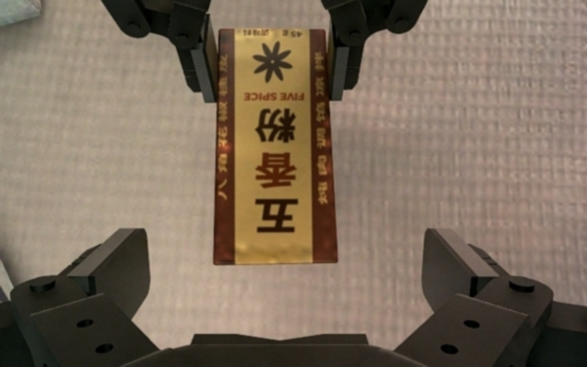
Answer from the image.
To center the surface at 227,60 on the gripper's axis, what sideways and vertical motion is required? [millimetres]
left 30 millimetres, up 62 millimetres
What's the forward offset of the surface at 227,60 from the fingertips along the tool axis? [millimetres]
roughly 89 millimetres
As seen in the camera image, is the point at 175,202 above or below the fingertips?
above
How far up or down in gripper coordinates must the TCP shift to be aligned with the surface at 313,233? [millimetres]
down 15 millimetres
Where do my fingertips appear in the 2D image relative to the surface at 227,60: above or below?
below
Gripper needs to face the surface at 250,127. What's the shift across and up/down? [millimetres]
left 18 millimetres, up 31 millimetres
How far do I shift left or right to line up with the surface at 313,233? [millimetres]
right 11 millimetres
